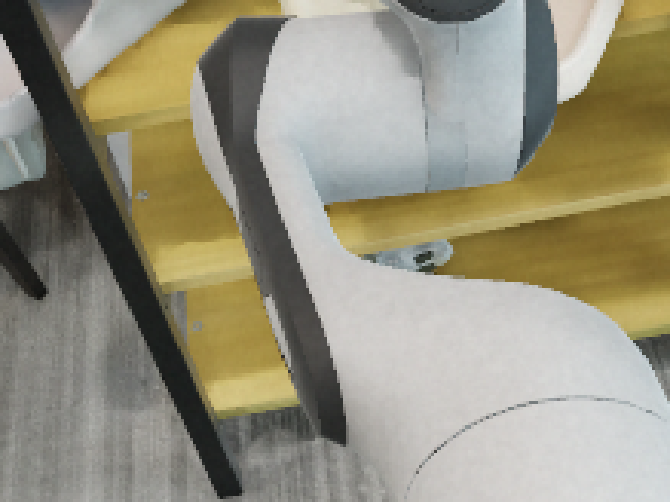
the spot at x=374, y=44 vs the spot at x=114, y=228 nearer camera:
The spot at x=374, y=44.
real distance the spot at x=377, y=96 to the spot at x=442, y=148:
1.6in.
the spot at x=494, y=448-the spot at x=377, y=96 closer to camera:
The spot at x=494, y=448.
camera-nearest of the spot at x=166, y=411 and the spot at x=307, y=56:
The spot at x=307, y=56.
the spot at x=442, y=148 distance from viewpoint:
26.4in.
distance between the spot at x=307, y=56 and the spot at x=114, y=228:
15.9in.
true distance the spot at x=374, y=44 to the spot at x=494, y=448:
10.2in.
